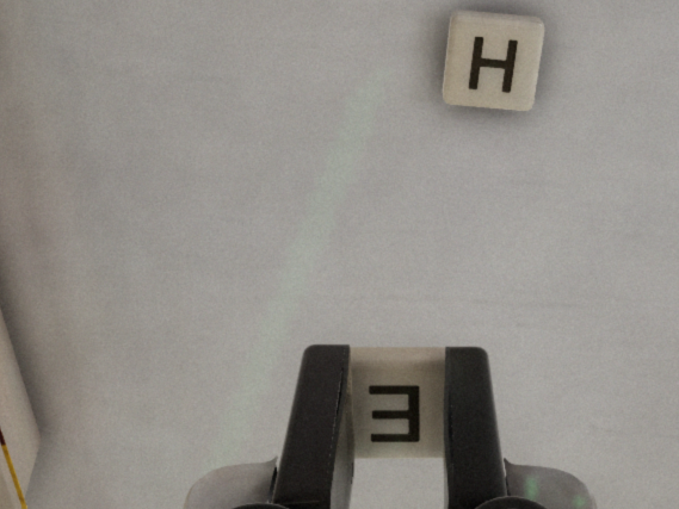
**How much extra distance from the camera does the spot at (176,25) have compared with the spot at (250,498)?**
77 mm

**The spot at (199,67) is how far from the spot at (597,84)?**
85 mm

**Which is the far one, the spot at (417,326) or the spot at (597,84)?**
The spot at (417,326)

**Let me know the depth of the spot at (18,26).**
208 mm

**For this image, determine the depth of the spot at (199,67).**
209 mm

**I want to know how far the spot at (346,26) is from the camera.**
203 mm

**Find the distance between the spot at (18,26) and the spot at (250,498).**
125 mm

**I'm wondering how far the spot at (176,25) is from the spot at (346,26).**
36 mm

